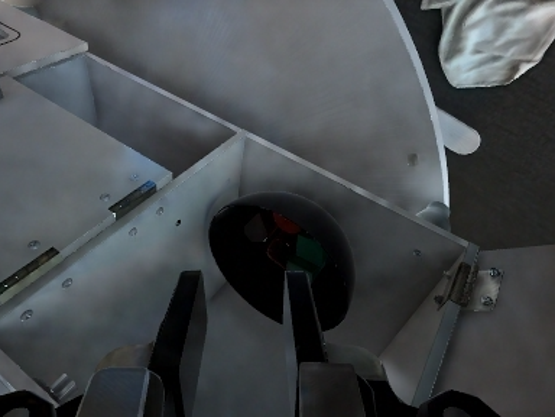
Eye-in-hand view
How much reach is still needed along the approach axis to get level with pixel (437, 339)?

approx. 11.6 centimeters

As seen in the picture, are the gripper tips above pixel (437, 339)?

yes

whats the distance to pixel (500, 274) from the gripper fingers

approx. 27.6 centimeters

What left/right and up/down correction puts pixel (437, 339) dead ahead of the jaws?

right by 13.1 centimeters / down by 12.8 centimeters

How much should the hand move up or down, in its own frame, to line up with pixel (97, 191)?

down by 5.3 centimeters

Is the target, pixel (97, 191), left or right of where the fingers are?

left

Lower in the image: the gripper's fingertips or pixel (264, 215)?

the gripper's fingertips

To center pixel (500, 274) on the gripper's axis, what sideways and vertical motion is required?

right by 19.6 centimeters / down by 10.6 centimeters

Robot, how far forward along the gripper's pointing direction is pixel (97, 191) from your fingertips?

approx. 20.3 centimeters

